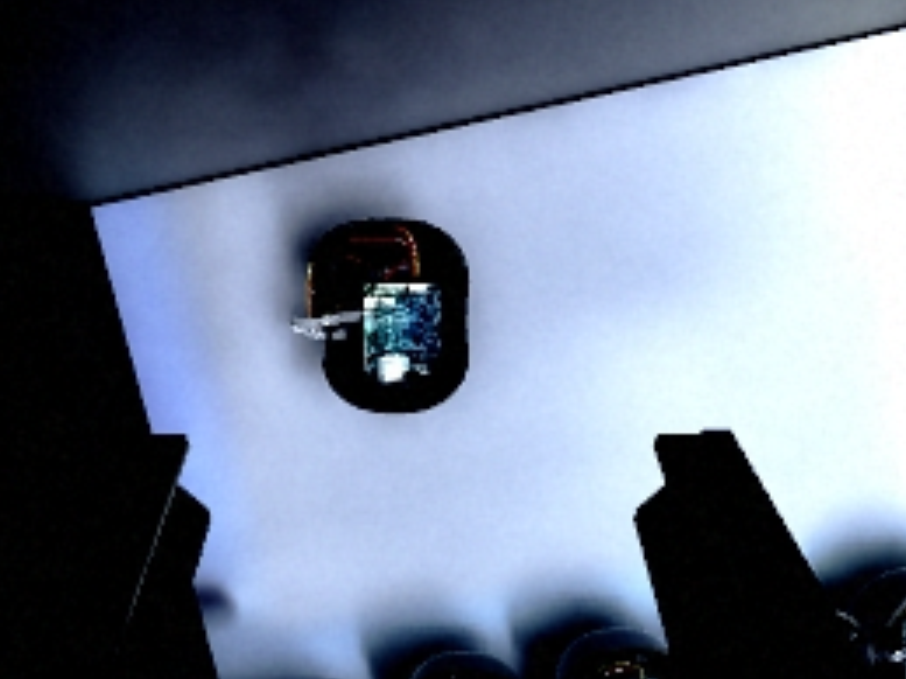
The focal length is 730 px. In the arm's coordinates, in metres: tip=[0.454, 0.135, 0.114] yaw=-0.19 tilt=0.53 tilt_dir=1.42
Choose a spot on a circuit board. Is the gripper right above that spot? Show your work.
Circuit board: at (390, 327)
Spot straight below the gripper: (437, 317)
Gap right in the image ≈ -0.023 m
Gap up in the image ≈ -0.004 m
Image right, in the arm's axes = (cos(yaw), sin(yaw)) = (cos(-0.19), sin(-0.19)) = (0.982, -0.189)
Image up, in the arm's axes = (-sin(yaw), cos(yaw)) = (0.189, 0.982)
Move = gap right · image right + gap up · image up = -0.023 · (0.982, -0.189) + (-0.004) · (0.189, 0.982) = (-0.023, 0.000) m
Goal = tip + move = (0.454, 0.135) + (-0.023, 0.000) = (0.431, 0.135) m
Distance to move = √((-0.023)² + 0.000²) = 0.023 m
Lined up (within 0.02 m)? 0.023 ≥ 0.02, so no
